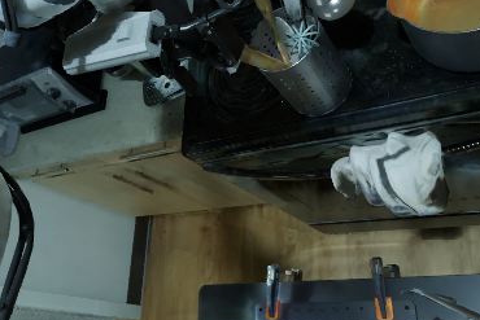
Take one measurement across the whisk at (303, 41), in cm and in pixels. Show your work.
Real span ≈ 5.0 cm
Opposite edges: (293, 24), (311, 53)
Apparent span = √((311 - 293)² + (53 - 24)²) = 34 px
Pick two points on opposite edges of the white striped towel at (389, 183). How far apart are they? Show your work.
Real span ≈ 13.9 cm
Opposite edges: (388, 134), (391, 211)
Apparent span = √((391 - 388)² + (211 - 134)²) = 77 px
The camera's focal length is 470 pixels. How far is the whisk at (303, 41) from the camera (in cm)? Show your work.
Distance from the camera = focal length × real span / apparent span = 470 × 5.0 / 34 = 69.1 cm
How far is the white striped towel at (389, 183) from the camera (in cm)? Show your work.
Distance from the camera = focal length × real span / apparent span = 470 × 13.9 / 77 = 84.8 cm
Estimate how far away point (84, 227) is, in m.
1.995
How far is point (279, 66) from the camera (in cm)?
78.2
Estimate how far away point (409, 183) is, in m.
0.808
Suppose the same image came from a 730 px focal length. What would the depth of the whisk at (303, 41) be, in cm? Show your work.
Distance from the camera = focal length × real span / apparent span = 730 × 5.0 / 34 = 107.4 cm
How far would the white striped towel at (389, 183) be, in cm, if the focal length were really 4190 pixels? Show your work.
Distance from the camera = focal length × real span / apparent span = 4190 × 13.9 / 77 = 756.4 cm
